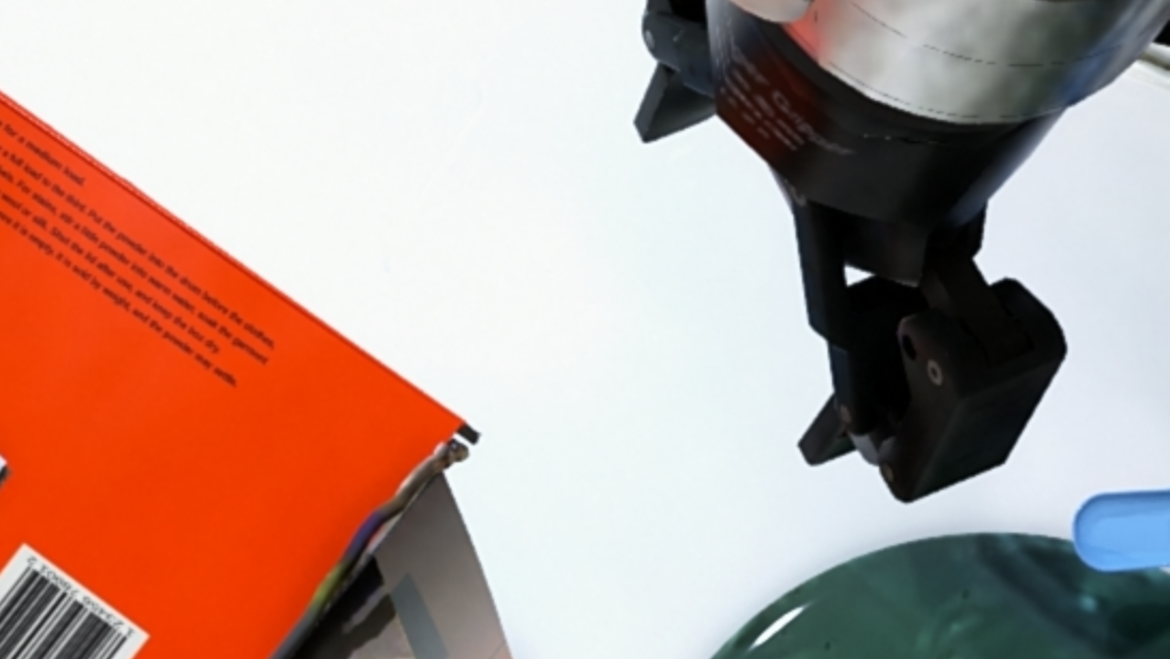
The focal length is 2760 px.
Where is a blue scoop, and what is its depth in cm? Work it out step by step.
Pixel: (1104, 520)
Edges: (1119, 492), (1123, 570)
Span in pixels = sqrt((1123 - 1119)^2 + (570 - 492)^2) = 78 px
Real span ≈ 2.5 cm
Depth = focal length * real span / span in pixels = 2760 * 2.5 / 78 = 88.5 cm
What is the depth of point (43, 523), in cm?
66.3
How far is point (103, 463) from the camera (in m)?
0.665
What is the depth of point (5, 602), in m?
0.660
